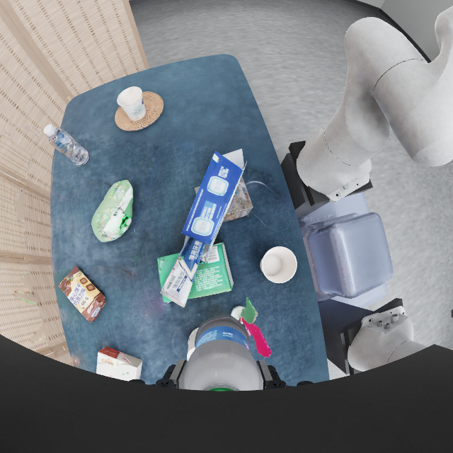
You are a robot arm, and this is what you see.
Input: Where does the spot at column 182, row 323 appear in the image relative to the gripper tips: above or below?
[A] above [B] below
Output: [A] above
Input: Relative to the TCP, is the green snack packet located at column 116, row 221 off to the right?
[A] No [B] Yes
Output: [A] No
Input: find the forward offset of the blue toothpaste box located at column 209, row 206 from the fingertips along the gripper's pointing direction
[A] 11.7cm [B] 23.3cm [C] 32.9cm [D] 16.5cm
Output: [B] 23.3cm
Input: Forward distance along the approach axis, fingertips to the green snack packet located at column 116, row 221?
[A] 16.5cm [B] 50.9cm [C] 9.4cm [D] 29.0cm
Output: [D] 29.0cm
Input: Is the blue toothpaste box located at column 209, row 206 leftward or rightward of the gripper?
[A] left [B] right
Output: [A] left
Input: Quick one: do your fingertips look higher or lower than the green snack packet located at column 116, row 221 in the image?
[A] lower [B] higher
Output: [A] lower
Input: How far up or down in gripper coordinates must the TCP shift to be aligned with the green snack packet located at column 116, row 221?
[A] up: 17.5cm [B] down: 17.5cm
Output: [A] up: 17.5cm
